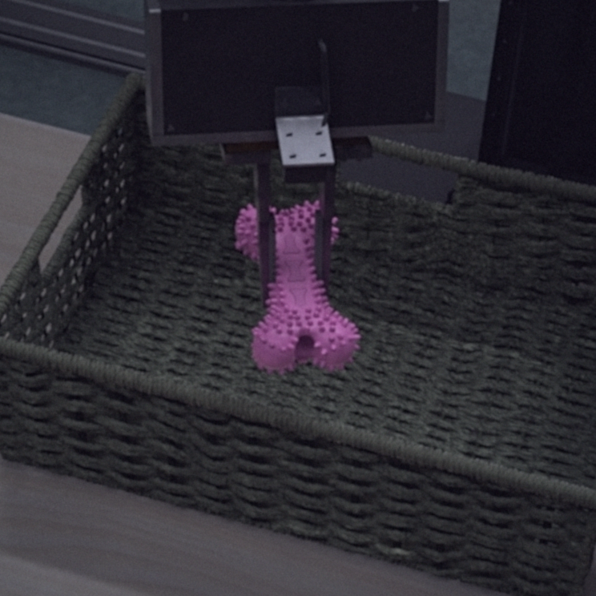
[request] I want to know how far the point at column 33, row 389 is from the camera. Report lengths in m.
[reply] ~1.33 metres
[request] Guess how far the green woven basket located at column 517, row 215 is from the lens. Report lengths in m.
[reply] ~1.46 metres
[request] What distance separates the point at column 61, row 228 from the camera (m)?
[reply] ~1.54 metres
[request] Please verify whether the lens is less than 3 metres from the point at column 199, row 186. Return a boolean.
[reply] true
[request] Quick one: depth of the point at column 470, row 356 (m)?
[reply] ~1.47 metres
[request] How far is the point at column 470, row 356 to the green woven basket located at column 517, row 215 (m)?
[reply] ~0.10 metres
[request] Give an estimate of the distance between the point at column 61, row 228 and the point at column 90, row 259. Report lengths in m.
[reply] ~0.06 metres
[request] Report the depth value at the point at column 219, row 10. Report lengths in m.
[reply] ~1.17 metres
